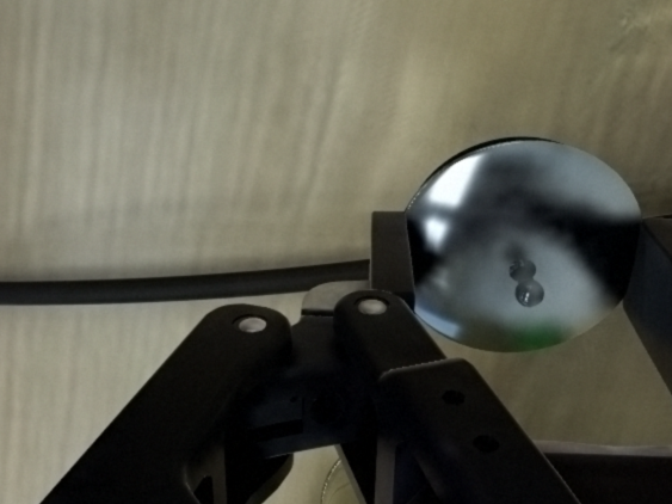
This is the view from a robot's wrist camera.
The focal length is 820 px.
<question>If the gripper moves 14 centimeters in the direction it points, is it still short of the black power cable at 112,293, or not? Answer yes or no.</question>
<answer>no</answer>
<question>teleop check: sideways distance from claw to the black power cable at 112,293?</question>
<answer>left: 11.3 centimeters</answer>
